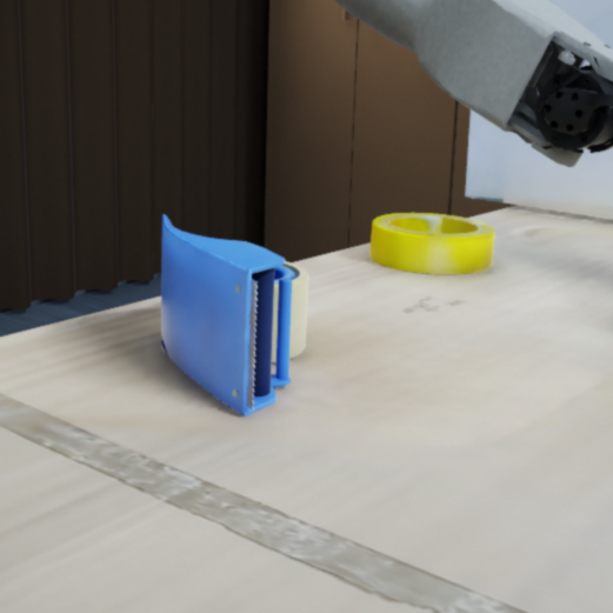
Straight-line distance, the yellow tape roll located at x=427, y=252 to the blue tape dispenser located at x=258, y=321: 32.2cm.
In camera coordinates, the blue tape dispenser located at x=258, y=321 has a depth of 48.8cm.
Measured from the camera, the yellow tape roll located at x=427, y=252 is 78.1cm away.
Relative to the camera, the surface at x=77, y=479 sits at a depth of 41.0cm.
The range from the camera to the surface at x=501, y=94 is 77.7cm.
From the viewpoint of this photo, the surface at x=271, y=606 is 32.4cm away.
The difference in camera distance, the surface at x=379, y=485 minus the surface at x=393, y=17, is -43.1cm.
